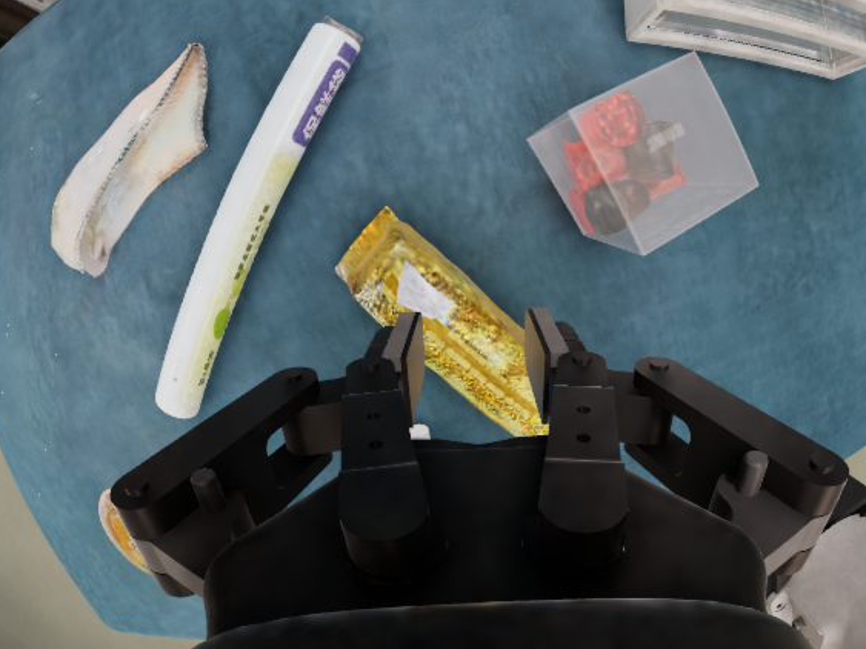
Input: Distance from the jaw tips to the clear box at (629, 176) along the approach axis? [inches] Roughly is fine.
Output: Approximately 3 in.
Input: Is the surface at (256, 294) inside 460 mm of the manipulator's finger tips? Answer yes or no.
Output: Yes.
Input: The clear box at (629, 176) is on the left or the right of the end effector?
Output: It's right for the clear box at (629, 176).
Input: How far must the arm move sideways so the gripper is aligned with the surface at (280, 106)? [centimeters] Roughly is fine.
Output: 12 cm left.
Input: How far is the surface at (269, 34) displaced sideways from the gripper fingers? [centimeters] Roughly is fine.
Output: Estimate: 15 cm left.
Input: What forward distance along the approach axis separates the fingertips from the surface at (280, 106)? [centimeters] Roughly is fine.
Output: 16 cm or so.
